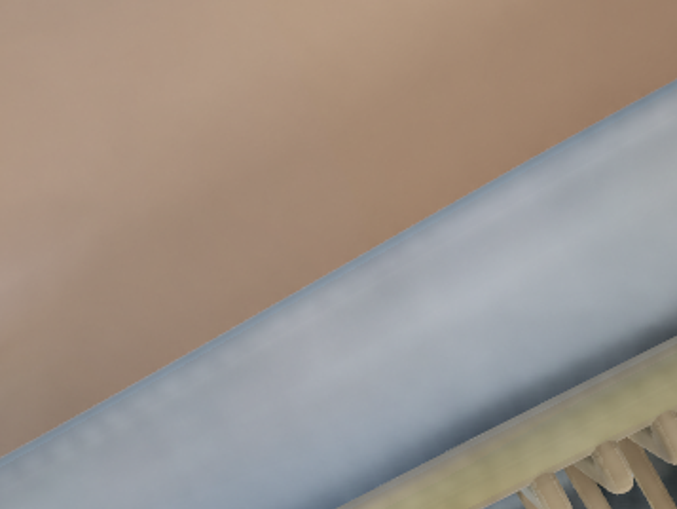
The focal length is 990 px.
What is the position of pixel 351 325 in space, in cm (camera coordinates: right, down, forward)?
(0.2, 1.0, 13.2)

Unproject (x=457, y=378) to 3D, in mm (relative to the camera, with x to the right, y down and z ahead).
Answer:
(16, 16, 130)

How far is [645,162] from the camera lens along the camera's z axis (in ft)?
0.423

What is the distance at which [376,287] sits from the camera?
0.431 feet

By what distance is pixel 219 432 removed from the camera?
0.133 meters

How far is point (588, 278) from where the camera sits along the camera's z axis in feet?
0.424

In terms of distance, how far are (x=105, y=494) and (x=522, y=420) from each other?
0.057m

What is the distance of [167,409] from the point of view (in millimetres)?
134

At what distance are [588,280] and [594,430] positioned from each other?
0.020 metres

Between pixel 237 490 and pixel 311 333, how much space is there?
0.024m

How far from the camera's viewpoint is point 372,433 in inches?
5.16

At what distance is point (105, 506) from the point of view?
13.4 cm

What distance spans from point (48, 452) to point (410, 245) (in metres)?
0.057

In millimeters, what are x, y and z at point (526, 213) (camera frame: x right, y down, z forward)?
(25, -5, 130)

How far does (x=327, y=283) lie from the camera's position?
13.3cm

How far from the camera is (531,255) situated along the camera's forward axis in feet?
0.426

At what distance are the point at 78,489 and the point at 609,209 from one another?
0.081m
